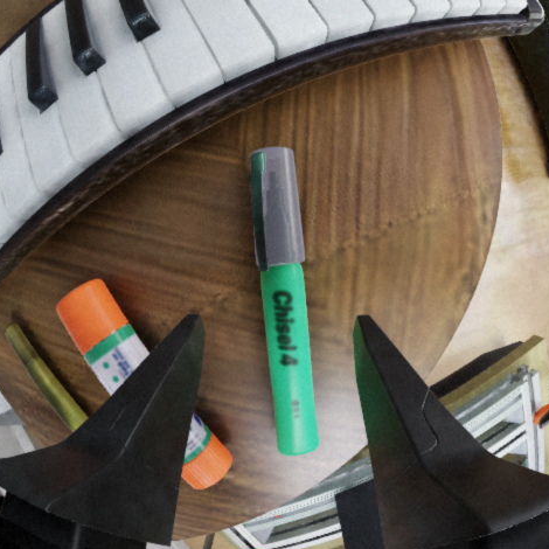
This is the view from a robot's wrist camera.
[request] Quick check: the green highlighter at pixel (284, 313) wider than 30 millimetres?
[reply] no
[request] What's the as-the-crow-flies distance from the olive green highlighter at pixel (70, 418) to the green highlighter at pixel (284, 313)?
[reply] approximately 126 millimetres
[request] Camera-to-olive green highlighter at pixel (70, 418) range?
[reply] approximately 119 millimetres
